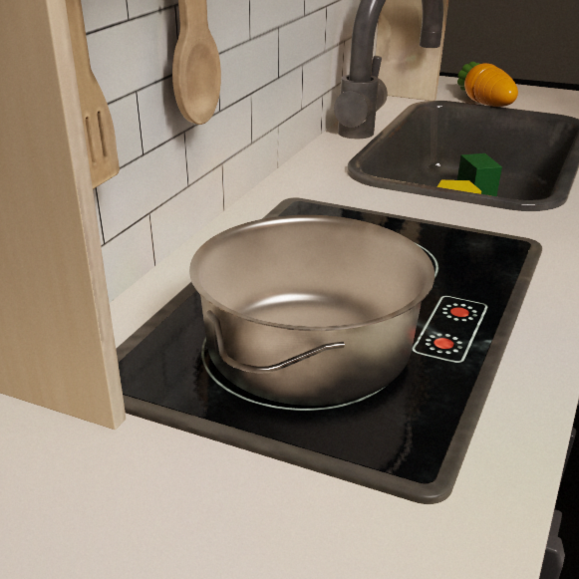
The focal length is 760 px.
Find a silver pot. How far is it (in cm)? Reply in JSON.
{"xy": [296, 285], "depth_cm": 45.0}
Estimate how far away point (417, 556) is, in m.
0.301
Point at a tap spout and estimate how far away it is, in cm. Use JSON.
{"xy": [364, 15], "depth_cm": 65.7}
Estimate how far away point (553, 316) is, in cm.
44.9
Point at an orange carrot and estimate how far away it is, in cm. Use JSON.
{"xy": [489, 80], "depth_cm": 75.8}
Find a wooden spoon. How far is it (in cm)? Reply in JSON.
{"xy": [192, 67], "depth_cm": 44.9}
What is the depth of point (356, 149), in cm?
68.4
